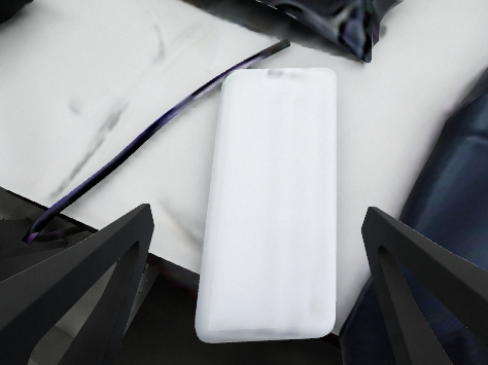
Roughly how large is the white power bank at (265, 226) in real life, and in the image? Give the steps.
True size ≈ 14.6 cm
Edge pixels: (264, 340), (267, 68)
Size in pixels = √((267 − 264)² + (340 − 68)²) = 272 px
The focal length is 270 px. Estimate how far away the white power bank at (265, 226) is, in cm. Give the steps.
Depth = focal length × true size / size in pixels = 270 × 14.6 / 272 = 14.5 cm
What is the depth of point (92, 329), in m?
0.09
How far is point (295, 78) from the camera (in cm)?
16.4
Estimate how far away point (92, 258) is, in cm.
7.2
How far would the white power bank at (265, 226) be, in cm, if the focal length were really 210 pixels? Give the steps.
Depth = focal length × true size / size in pixels = 210 × 14.6 / 272 = 11.3 cm
